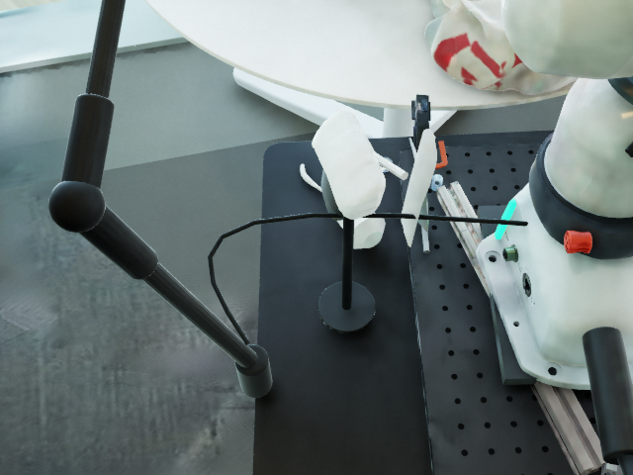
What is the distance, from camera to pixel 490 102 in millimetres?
1000

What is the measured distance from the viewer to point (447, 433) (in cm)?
73.4

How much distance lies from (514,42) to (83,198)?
307 millimetres

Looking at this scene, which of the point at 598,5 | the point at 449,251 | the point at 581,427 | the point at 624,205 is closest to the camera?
the point at 598,5

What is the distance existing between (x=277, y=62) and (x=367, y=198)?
1.580 feet

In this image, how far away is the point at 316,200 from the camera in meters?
0.914

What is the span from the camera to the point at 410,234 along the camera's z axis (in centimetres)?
77.3

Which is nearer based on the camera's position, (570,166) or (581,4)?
(581,4)

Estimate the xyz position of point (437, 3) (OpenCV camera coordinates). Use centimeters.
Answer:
(16.8, -32.5, 109.0)

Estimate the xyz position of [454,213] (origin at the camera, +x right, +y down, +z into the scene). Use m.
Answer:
(0.150, -0.026, 0.854)

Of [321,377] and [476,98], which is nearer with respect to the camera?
[321,377]

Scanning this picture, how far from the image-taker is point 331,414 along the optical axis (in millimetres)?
765

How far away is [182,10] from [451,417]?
690mm

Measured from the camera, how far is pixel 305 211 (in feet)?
2.969

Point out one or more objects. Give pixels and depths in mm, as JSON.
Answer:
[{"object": "white rounded block", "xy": [363, 194], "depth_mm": 621}]

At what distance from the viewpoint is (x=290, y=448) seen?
746mm

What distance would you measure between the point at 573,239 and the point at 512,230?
0.109 m

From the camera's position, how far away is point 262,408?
0.769m
